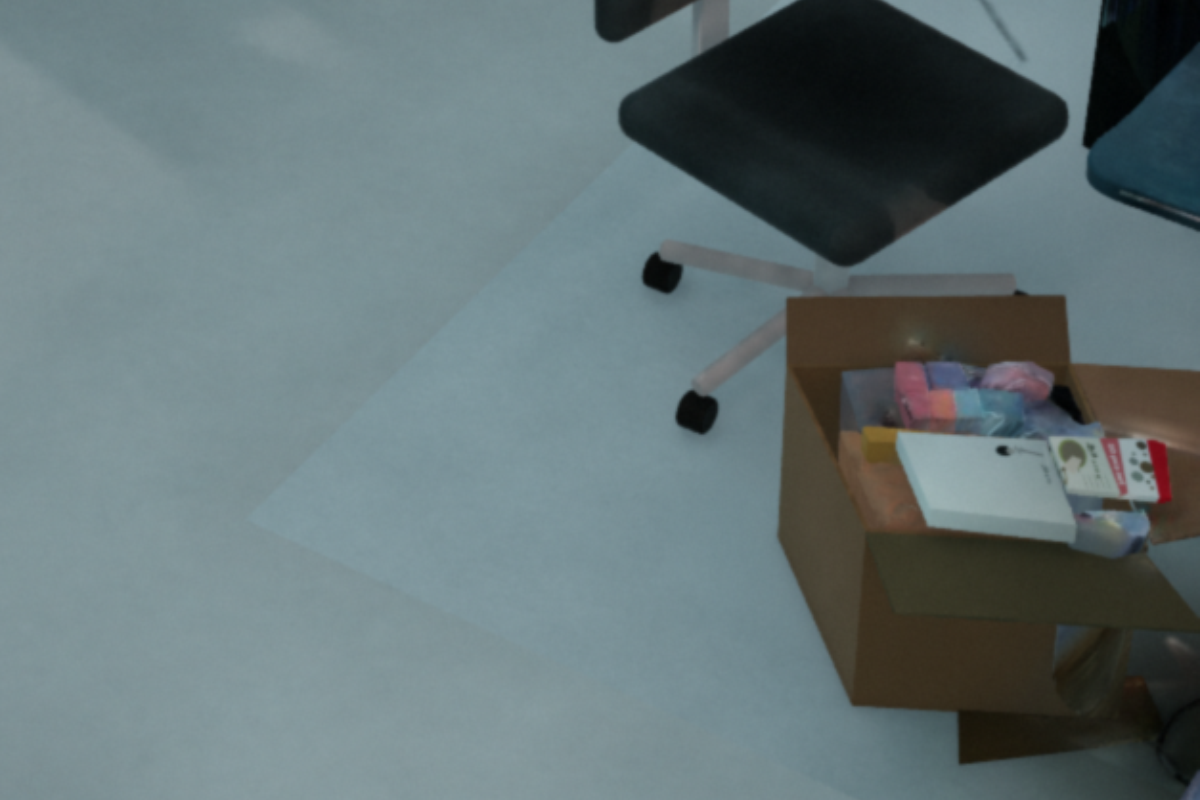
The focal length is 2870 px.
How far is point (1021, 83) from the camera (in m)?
4.037
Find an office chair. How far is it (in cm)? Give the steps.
Pixel: (910, 129)
Opposite edges: (618, 114), (1067, 114)
Apparent size = 1067 - 618 = 449 px
Real size ≈ 62.6 cm
Depth = focal length * real size / apparent size = 2870 * 62.6 / 449 = 400.1 cm
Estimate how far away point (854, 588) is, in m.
3.672
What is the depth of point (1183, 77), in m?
3.606
